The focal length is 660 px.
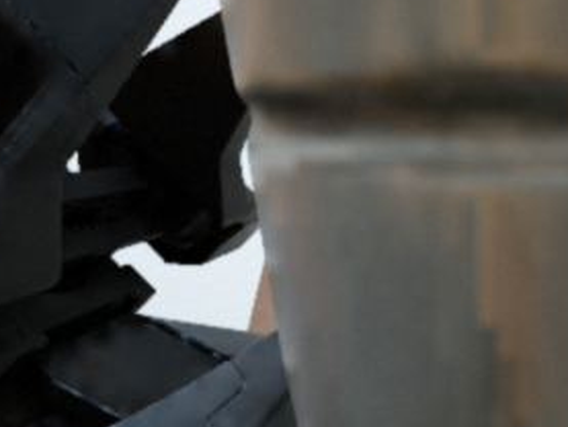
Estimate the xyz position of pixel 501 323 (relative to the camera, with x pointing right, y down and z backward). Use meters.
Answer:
(0.014, 0.007, -0.042)

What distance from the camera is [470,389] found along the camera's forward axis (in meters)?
0.044

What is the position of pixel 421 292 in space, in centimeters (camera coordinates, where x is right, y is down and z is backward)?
(1.0, 0.5, -4.4)

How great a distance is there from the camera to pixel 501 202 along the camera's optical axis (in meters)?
0.040

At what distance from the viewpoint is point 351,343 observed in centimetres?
5.0

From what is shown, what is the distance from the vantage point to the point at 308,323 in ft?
0.178

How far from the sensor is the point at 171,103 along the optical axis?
21.2cm

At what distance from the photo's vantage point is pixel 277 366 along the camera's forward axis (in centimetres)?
7.8

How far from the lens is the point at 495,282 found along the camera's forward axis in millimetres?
41

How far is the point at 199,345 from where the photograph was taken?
0.670ft

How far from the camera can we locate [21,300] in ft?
0.572

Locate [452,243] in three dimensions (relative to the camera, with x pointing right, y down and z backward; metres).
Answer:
(0.011, 0.002, -0.042)
